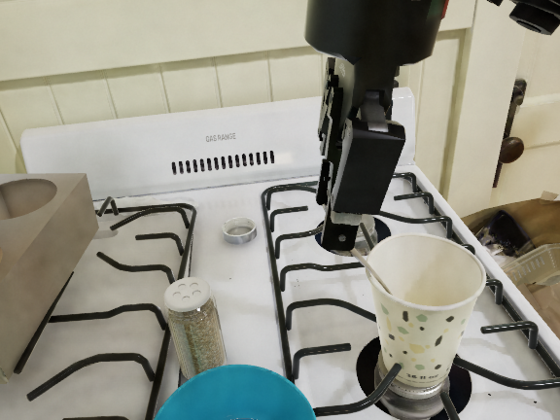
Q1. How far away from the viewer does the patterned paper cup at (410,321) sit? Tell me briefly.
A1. Roughly 343 millimeters from the viewpoint.

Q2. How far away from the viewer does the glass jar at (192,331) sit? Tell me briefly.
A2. Roughly 369 millimeters from the viewpoint.

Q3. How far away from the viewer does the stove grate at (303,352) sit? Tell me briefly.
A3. Roughly 392 millimeters from the viewpoint.

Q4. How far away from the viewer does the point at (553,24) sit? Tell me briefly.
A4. Roughly 220 millimeters from the viewpoint.

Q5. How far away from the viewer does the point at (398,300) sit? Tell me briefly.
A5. Roughly 332 millimeters from the viewpoint.

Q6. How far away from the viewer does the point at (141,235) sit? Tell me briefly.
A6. Roughly 517 millimeters from the viewpoint.

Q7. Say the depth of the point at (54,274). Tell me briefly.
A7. Looks like 434 millimeters.

